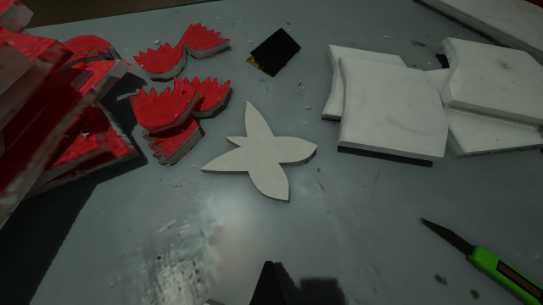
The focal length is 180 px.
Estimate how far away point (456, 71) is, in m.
0.192
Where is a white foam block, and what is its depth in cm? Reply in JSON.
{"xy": [515, 77], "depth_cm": 18.8}
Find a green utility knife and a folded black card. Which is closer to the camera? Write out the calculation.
Green utility knife: at (525, 291), depth ≈ 11.9 cm
Folded black card: at (279, 48), depth ≈ 23.0 cm
Compare the depths: 11.9 < 23.0
Closer: green utility knife
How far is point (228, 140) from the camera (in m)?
0.170
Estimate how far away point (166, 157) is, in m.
0.158
